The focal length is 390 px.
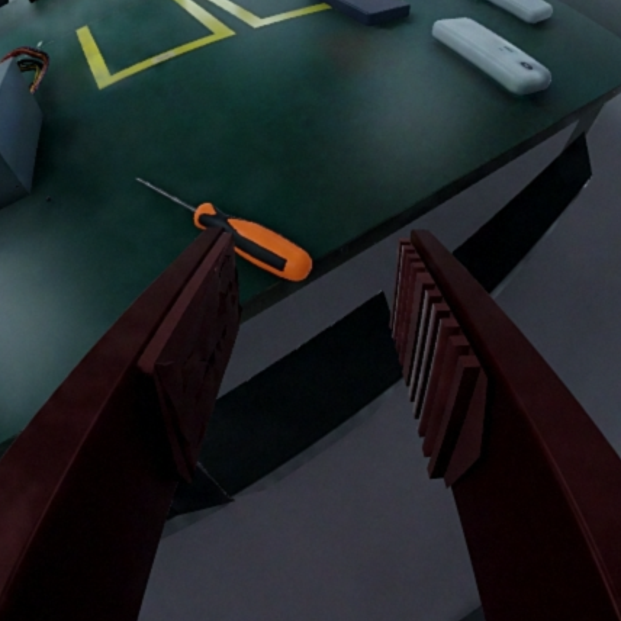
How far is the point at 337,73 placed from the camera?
35.0cm

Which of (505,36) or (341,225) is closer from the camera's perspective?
(341,225)

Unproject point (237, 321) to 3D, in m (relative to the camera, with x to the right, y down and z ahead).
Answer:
(-0.015, 0.002, 0.079)

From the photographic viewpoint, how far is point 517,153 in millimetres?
323

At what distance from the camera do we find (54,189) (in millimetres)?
290

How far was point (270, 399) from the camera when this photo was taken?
54.6cm

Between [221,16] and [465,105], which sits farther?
[221,16]

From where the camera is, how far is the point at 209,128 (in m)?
0.314

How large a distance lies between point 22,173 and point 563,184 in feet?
3.138

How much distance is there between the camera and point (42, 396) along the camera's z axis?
0.706 feet

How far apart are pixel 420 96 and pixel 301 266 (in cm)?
23.9

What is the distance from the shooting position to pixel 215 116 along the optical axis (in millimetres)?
321

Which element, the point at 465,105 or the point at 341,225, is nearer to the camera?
the point at 341,225

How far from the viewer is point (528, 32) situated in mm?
425

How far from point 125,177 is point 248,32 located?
0.268 meters

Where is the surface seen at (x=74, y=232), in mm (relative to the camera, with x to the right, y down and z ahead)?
(-188, -57, 269)

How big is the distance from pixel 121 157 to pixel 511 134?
0.366 m
